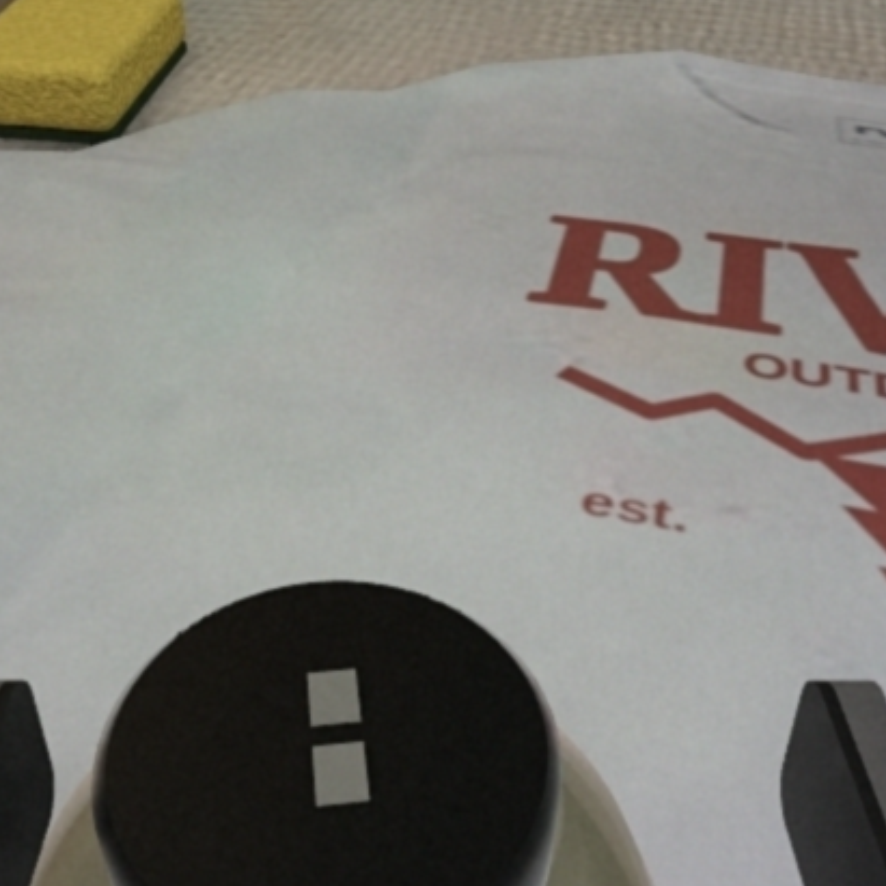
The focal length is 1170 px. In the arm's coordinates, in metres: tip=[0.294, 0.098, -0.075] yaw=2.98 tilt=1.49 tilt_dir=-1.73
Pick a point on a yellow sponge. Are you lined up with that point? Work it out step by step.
Yellow sponge: at (46, 87)
Going straight down, the gripper lands at: (417, 722)
Error right in the image ≈ -0.140 m
Error up in the image ≈ 0.332 m
Image right, in the arm's axes = (cos(yaw), sin(yaw)) = (cos(2.98), sin(2.98)) = (-0.987, 0.161)
Image up, in the arm's axes = (-sin(yaw), cos(yaw)) = (-0.161, -0.987)
Move = error right × image right + error up × image up = -0.140 × (-0.987, 0.161) + 0.332 × (-0.161, -0.987) = (0.085, -0.350) m
Target = tip + move = (0.294, 0.098) + (0.085, -0.350) = (0.379, -0.252) m
Length of the move = √(0.085² + (-0.350)²) = 0.360 m
Lined up (within 0.02 m)? 0.360 ≥ 0.02, so no
